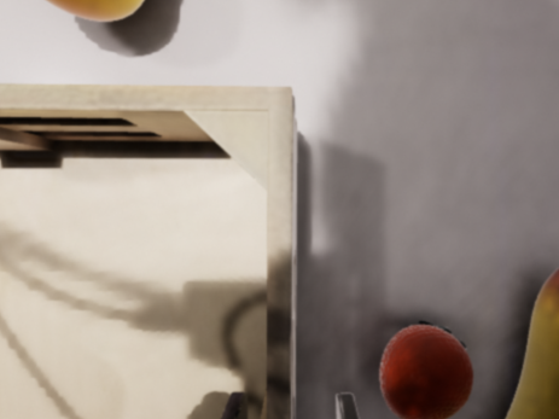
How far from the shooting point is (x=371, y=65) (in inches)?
5.46

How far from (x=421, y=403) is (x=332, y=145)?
0.403 ft

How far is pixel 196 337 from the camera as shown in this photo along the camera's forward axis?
14.8 centimetres

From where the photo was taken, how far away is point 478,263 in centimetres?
13.6

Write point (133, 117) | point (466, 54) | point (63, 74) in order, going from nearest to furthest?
point (133, 117)
point (466, 54)
point (63, 74)

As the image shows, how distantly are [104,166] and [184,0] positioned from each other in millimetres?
96

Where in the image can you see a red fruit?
[426,380]

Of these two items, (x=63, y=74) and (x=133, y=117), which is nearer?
(x=133, y=117)

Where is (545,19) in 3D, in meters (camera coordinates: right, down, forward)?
(0.142, -0.101, 0.128)

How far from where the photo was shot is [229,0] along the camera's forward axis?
145 millimetres

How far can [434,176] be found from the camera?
0.14 m

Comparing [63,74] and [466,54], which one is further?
[63,74]

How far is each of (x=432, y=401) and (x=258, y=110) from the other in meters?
0.13

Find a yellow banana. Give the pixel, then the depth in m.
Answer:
(554, 402), 0.108 m

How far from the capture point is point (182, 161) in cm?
14.5

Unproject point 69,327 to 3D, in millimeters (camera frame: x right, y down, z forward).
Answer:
(-108, 62, 155)

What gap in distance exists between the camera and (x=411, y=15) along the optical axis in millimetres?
135

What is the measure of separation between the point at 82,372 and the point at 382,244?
0.569 ft

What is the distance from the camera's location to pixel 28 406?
159mm
